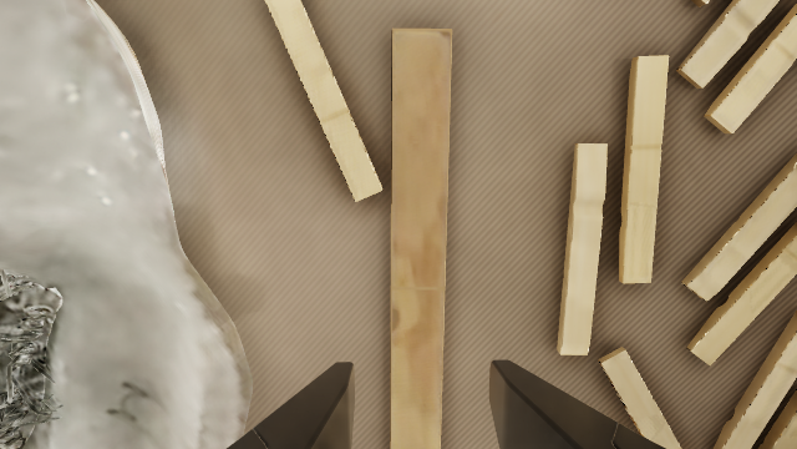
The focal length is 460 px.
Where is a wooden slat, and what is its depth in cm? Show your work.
Location: (414, 409)
Opposite edges: (391, 238), (446, 238)
Size in the image = 446 - 391 = 55 px
Physical size ≈ 1.9 cm
Distance from the camera = focal length * physical size / size in the image = 460 * 1.9 / 55 = 15.9 cm
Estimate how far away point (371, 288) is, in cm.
16.4
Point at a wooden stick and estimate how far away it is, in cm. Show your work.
Location: (349, 136)
Opposite edges: (310, 101), (339, 88)
Size in the image = sqrt((339 - 310)^2 + (101 - 88)^2) = 32 px
Physical size ≈ 1.0 cm
Distance from the camera = focal length * physical size / size in the image = 460 * 1.0 / 32 = 14.4 cm
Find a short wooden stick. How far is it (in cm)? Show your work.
Location: (644, 162)
Opposite edges: (632, 282), (650, 56)
Size in the image = sqrt((650 - 632)^2 + (282 - 56)^2) = 227 px
Physical size ≈ 7.4 cm
Distance from the camera = focal length * physical size / size in the image = 460 * 7.4 / 227 = 15.0 cm
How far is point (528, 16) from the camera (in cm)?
14.7
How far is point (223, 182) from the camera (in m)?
0.157
